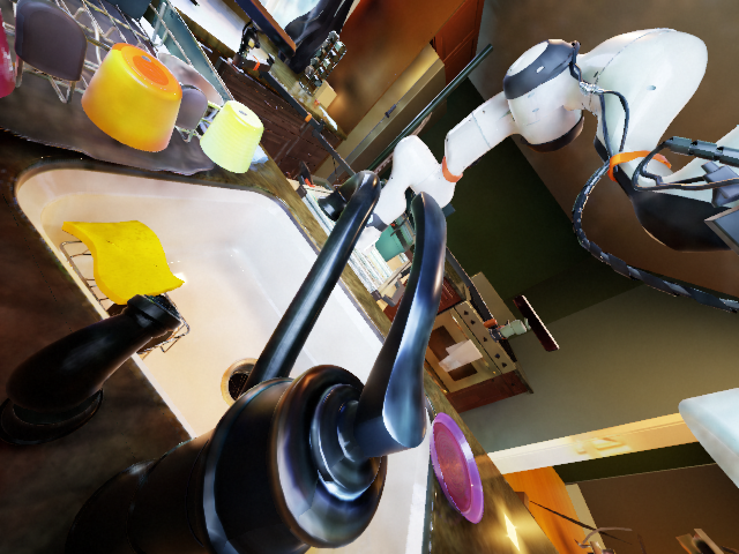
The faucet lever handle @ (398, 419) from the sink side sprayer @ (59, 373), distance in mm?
168 mm
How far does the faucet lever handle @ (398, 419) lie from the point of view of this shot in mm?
62 mm
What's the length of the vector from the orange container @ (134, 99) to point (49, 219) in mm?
197 mm
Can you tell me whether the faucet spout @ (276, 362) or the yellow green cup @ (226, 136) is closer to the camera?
the faucet spout
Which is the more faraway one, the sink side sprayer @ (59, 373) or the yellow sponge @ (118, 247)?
the yellow sponge
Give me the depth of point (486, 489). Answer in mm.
559 mm
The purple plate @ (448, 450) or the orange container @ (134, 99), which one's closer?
the orange container
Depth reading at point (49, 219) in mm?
284 mm
